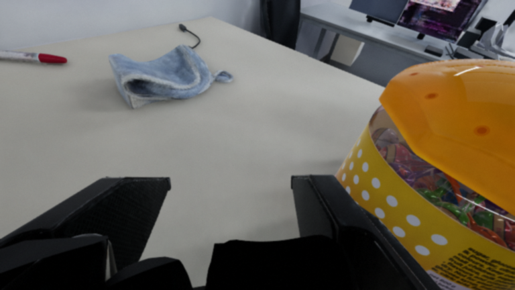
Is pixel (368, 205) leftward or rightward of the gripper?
right
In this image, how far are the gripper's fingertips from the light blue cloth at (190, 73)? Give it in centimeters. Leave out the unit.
40.8
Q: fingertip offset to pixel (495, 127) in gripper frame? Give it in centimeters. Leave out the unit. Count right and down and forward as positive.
[12.3, -2.1, 1.6]
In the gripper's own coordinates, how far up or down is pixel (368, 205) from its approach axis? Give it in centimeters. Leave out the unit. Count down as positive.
4.5
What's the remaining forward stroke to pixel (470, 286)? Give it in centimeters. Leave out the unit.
2.4
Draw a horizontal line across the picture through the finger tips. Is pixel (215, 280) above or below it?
below
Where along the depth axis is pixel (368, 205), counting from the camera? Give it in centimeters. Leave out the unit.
16.6
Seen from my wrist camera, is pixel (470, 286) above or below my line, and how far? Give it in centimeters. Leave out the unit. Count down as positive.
8.0
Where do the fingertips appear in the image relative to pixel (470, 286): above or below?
above
